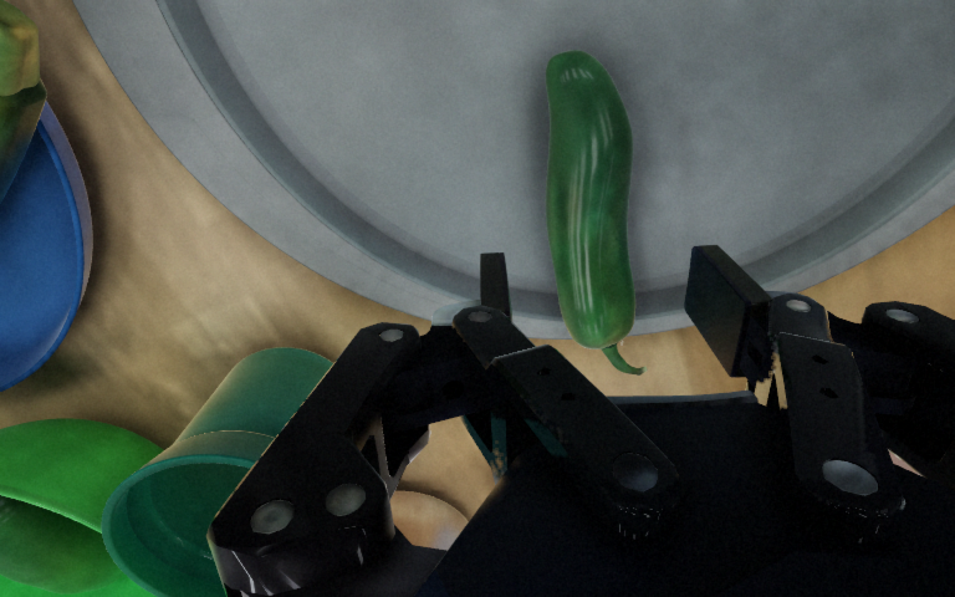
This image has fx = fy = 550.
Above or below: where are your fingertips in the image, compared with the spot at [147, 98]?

The fingertips appear below the spot at [147, 98] in the image.

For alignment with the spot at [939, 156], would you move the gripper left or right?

Right, no doubt.

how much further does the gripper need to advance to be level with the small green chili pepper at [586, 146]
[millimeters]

27 mm in the pointing direction.

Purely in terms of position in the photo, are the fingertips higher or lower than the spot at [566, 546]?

The fingertips are higher in the photo.

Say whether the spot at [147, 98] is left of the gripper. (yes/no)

yes

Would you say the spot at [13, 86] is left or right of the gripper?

Pretty sure it's left.

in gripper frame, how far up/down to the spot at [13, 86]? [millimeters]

It's 53 mm up.

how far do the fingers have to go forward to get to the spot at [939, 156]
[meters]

0.053 m ahead.

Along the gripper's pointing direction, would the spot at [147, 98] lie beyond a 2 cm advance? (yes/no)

yes

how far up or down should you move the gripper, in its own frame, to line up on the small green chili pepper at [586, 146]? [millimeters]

It's 33 mm up.

